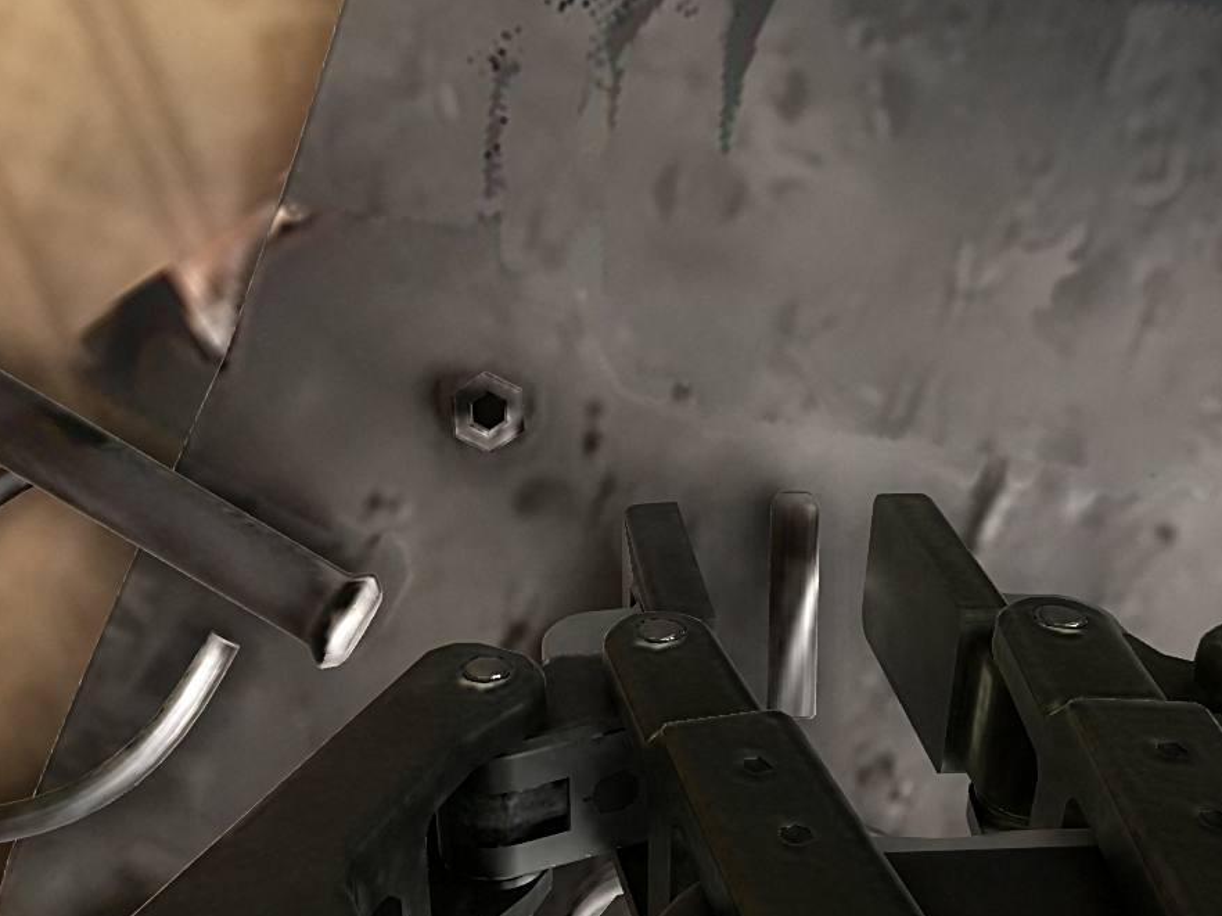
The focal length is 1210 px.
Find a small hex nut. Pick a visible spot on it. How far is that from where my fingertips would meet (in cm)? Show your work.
Where the fingertips would meet: at (769, 560), depth ~ 16.9 cm
Small hex nut: at (484, 381), depth ~ 17.3 cm
Forward = object depth - fingertip depth = 17.3 - 16.9 = 0.4 cm
Right of the fingertips ~ -4.0 cm
Down from the fingertips ~ -2.6 cm
Straight-line distance = sqrt(forward**2 + right**2 + down**2) = sqrt(0.4**2 + (-4.0)**2 + (-2.6)**2) = 4.8 cm
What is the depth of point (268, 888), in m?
0.090
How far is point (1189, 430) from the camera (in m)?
0.181
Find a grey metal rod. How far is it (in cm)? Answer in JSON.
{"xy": [787, 620], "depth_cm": 17.6}
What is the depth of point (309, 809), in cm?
9.9
